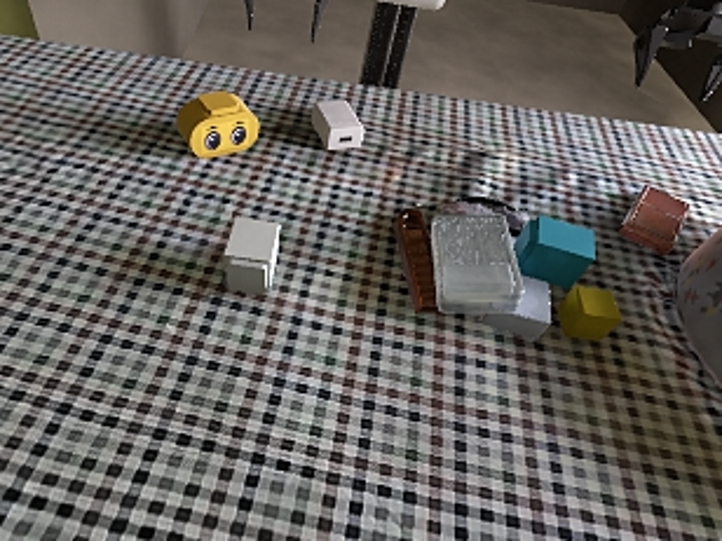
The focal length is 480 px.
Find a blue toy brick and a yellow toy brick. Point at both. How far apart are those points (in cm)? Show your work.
Blue toy brick: pixel (552, 247), depth ~ 32.6 cm
Yellow toy brick: pixel (202, 127), depth ~ 40.1 cm
Offset across the image ~ 27.6 cm
Depth offset = 40.1 - 32.6 = 7.5 cm
Straight-line distance = sqrt(offset across the image**2 + depth offset**2) = sqrt(27.6**2 + 7.5**2) = 28.6 cm
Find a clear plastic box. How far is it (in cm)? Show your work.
Location: (498, 289)
Edges: (434, 267), (515, 261)
Apparent size = sqrt((515 - 434)**2 + (267 - 261)**2) = 81 px
True size ~ 5.4 cm
Depth = focal length * true size / apparent size = 480 * 5.4 / 81 = 32.0 cm
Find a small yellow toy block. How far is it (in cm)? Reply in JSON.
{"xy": [598, 312], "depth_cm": 32.7}
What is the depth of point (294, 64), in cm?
211.0
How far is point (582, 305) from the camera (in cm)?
33.0
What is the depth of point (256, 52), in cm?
213.8
